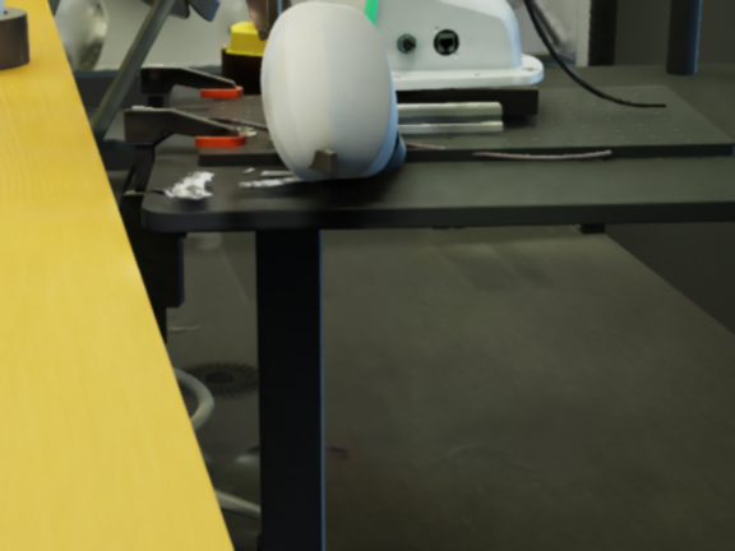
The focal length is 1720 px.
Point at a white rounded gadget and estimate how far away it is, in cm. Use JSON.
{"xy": [317, 110], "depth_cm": 128.6}
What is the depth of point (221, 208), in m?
1.332
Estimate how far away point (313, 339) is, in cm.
161.9
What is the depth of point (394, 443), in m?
3.347
